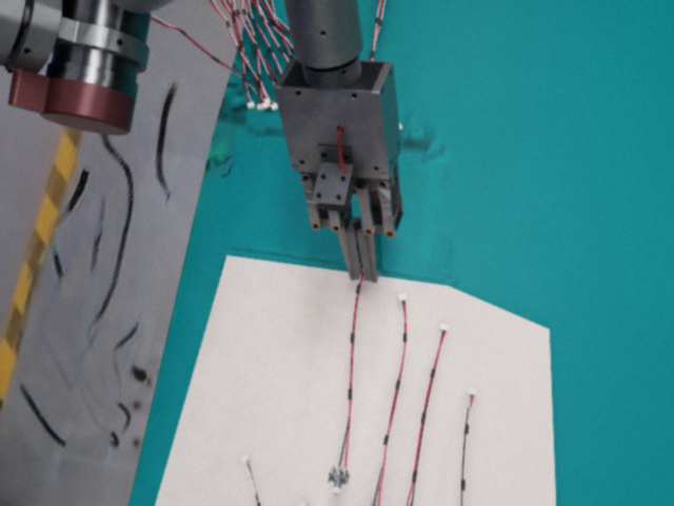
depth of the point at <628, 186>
Around 0.804 metres.
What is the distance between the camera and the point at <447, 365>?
About 0.728 metres.
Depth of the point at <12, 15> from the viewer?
It's roughly 0.592 metres from the lens.
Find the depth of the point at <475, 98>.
Close to 0.860 metres.
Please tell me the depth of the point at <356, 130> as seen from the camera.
0.601 metres.
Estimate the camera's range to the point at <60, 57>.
I'd estimate 0.648 metres.
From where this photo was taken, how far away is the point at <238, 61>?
The point at <238, 61> sits about 0.897 metres away.
